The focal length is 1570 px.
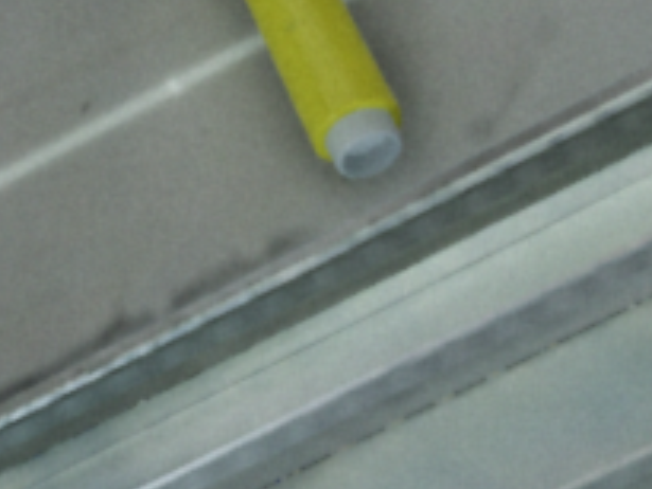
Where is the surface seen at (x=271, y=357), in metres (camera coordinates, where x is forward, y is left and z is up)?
(0.264, 0.009, -0.019)

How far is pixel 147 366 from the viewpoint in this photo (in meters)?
0.28

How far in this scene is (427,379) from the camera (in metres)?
0.26

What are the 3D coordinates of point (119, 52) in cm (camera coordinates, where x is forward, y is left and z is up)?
(29.8, 4.0, 3.7)

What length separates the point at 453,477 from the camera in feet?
0.78

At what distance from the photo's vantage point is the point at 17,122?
11.70 inches

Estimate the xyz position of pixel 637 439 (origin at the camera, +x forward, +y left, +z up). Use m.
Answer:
(0.232, -0.044, -0.028)

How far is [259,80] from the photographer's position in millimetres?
285

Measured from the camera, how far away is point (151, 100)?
29.0cm

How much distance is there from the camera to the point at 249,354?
265mm

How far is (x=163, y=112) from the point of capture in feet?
0.94

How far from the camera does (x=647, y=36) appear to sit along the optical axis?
0.27 meters
